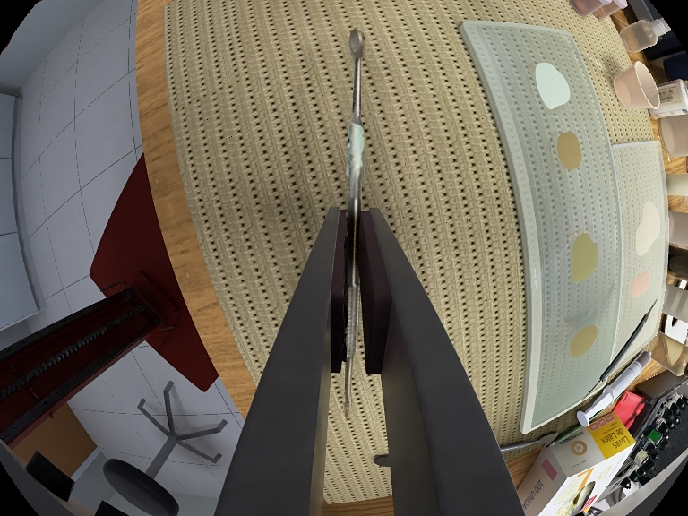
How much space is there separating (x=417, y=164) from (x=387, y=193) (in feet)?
0.068

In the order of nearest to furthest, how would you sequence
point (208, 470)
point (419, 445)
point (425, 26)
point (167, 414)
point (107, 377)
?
point (419, 445)
point (425, 26)
point (167, 414)
point (107, 377)
point (208, 470)

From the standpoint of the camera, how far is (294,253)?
5.20 inches

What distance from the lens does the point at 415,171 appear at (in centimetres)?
12.4

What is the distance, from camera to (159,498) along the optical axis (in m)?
0.545

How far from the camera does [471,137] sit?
0.396ft

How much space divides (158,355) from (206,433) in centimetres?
41.5

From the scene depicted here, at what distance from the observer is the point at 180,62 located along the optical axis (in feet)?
0.365

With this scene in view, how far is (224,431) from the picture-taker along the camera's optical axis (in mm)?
1059

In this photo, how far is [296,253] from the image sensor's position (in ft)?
0.433

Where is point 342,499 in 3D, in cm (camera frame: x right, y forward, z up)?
(-0.1, 17.1, -20.5)

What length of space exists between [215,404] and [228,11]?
1.326 m

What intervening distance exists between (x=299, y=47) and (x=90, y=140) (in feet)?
4.605

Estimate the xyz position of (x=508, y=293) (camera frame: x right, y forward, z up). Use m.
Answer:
(0.093, 0.136, -0.020)

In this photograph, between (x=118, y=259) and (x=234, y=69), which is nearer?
(x=234, y=69)

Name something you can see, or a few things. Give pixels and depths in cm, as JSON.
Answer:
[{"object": "white syringe", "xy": [621, 380], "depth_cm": 14.3}]

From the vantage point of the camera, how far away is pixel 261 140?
12.2 cm

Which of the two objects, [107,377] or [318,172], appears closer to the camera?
[318,172]
